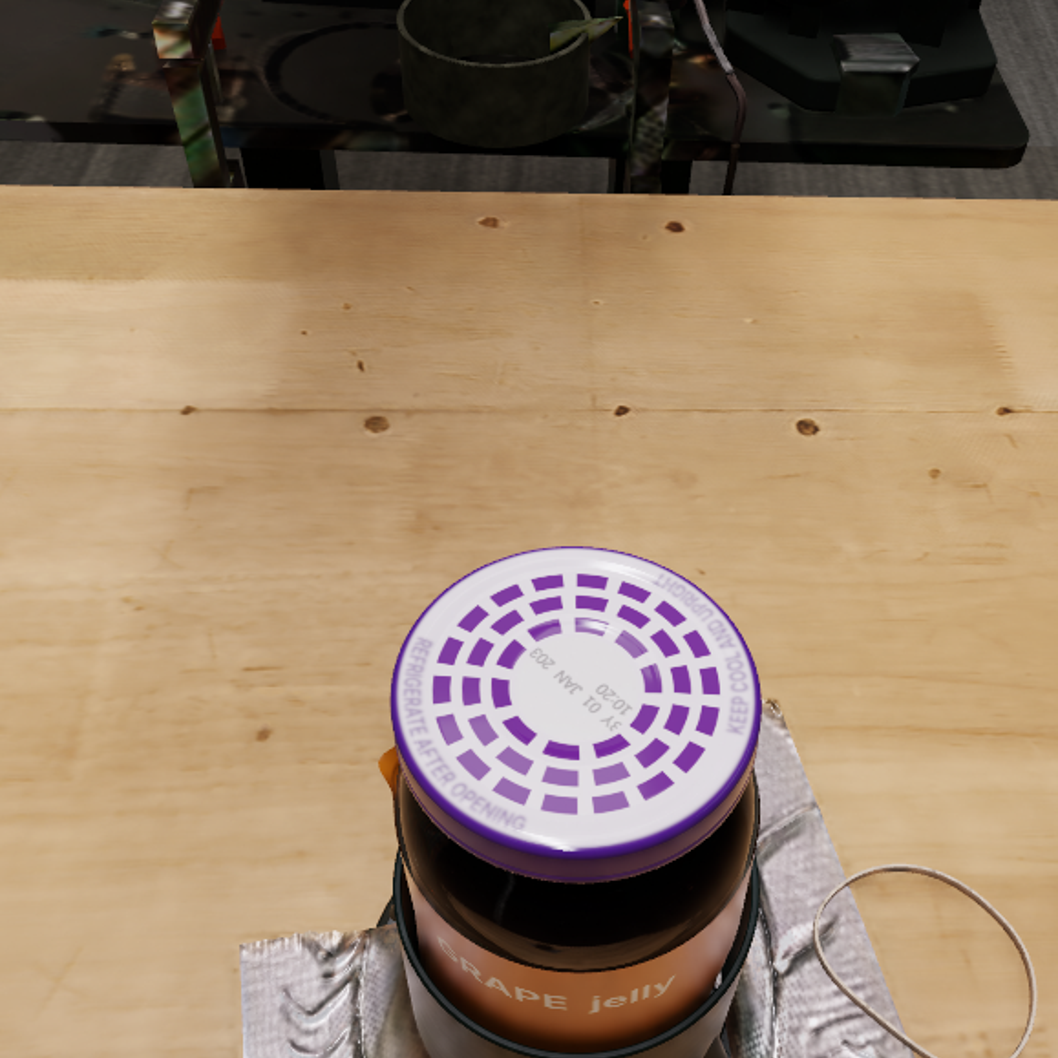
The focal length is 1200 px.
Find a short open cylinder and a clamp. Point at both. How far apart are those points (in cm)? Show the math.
Short open cylinder: at (561, 99), depth: about 62.7 cm
Clamp: at (187, 19), depth: about 56.6 cm
Gap across the image: about 17.5 cm
Depth gap = 62.7 - 56.6 = 6.1 cm
Total distance = sqrt(gap across the image^2 + depth gap^2) = sqrt(17.5^2 + 6.1^2) = 18.5 cm
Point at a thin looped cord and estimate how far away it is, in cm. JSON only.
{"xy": [892, 867], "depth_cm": 33.4}
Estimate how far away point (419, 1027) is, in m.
0.285
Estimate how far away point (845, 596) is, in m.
0.399
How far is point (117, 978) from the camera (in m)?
0.308
